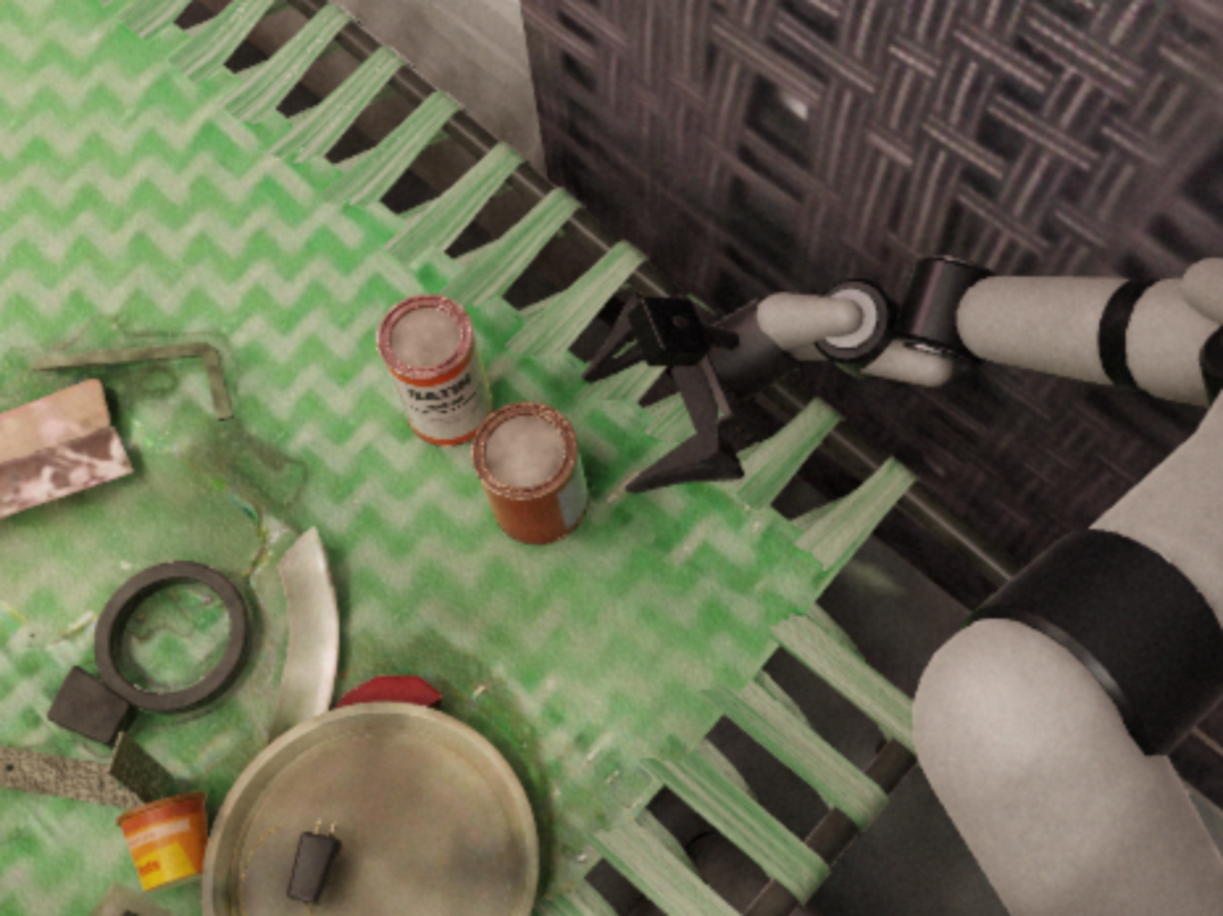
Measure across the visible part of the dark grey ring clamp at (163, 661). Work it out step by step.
Real size ≈ 10.6 cm
Edge pixels: (97, 625), (221, 694)
Apparent size = sqrt((221 - 97)^2 + (694 - 625)^2) = 142 px
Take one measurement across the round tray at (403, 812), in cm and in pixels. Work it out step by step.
Real size ≈ 22.1 cm
Edge pixels: (203, 875), (539, 875)
Apparent size = 539 - 203 = 336 px
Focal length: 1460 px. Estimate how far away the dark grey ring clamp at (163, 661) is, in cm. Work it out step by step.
Depth = focal length * real size / apparent size = 1460 * 10.6 / 142 = 109.0 cm
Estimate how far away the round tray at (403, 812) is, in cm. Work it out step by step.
Depth = focal length * real size / apparent size = 1460 * 22.1 / 336 = 96.0 cm
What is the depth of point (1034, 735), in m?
0.509
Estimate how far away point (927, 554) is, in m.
1.591
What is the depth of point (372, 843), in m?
0.992
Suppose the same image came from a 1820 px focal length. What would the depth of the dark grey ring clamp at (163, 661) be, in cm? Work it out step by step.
Depth = focal length * real size / apparent size = 1820 * 10.6 / 142 = 135.9 cm
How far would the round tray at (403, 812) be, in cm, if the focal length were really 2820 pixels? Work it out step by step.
Depth = focal length * real size / apparent size = 2820 * 22.1 / 336 = 185.5 cm
